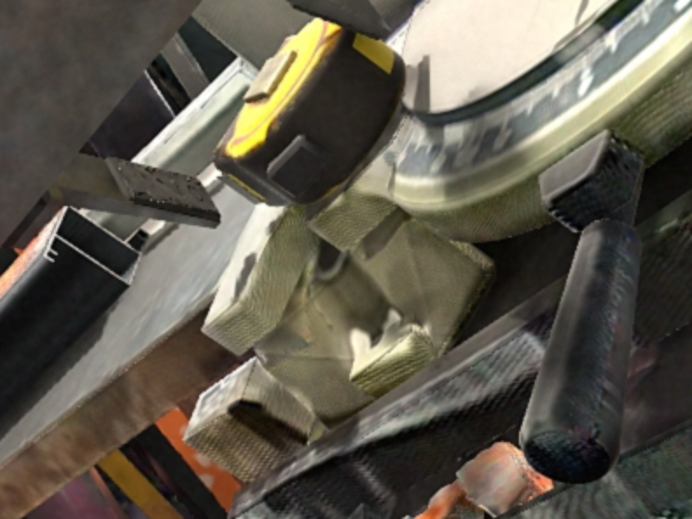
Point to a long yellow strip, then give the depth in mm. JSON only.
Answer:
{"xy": [159, 516], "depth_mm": 1353}

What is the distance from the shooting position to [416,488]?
0.68m

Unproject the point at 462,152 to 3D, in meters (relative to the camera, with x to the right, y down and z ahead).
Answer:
(0.038, -0.035, 0.564)

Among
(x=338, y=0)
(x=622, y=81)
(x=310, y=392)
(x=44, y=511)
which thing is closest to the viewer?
(x=622, y=81)

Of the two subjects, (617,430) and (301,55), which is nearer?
(617,430)

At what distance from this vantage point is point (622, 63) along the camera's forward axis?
496mm

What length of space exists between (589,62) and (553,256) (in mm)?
133

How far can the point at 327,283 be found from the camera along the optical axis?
68.0cm

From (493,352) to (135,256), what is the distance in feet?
1.04

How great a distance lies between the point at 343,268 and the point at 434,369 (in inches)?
2.50

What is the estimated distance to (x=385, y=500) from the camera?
689 mm

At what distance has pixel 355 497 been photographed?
27.30 inches

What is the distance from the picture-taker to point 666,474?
0.51 m

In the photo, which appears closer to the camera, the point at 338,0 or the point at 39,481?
the point at 338,0

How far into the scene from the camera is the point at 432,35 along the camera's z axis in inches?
25.91

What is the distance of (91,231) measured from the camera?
2.844 ft

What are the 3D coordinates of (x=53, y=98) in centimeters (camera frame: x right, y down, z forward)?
(-9.5, -5.2, 55.2)

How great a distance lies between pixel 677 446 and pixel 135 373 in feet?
1.06
